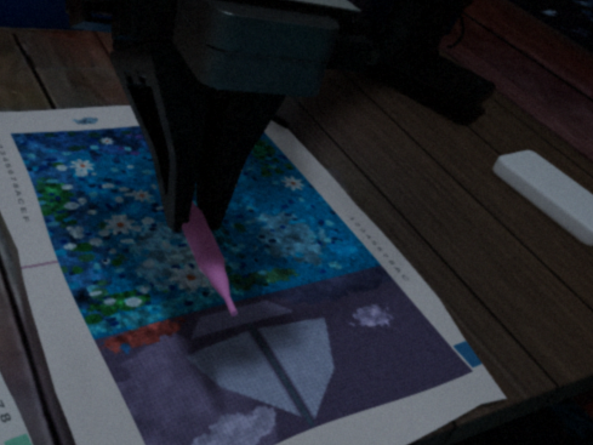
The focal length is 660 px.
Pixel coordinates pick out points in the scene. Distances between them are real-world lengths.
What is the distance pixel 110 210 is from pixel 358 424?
20.4cm

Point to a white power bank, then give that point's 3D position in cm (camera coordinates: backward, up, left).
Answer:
[576,204], at (-58.5, 1.6, -24.7)

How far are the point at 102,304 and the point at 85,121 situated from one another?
18.7 centimetres

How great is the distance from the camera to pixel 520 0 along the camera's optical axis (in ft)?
3.480

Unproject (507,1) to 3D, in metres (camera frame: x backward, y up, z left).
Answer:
(-0.912, 0.302, -0.289)

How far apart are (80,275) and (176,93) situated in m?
0.163

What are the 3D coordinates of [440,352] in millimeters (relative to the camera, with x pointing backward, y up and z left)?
(-405, -80, -89)

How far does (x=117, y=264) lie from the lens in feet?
1.256

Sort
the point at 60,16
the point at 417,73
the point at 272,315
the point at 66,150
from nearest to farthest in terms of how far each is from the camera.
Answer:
the point at 272,315
the point at 66,150
the point at 60,16
the point at 417,73

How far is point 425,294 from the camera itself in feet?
1.456

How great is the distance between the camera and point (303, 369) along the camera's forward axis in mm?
361

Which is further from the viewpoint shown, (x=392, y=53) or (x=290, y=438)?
(x=392, y=53)

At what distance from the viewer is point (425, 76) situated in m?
0.674

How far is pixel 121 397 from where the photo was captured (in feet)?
1.031

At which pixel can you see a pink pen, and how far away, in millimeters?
(204, 237), 276 millimeters

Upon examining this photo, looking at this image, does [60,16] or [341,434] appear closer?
[341,434]

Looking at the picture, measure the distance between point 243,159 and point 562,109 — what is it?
1.987 ft

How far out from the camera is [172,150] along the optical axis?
0.859 feet

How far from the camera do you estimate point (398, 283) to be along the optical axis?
446mm
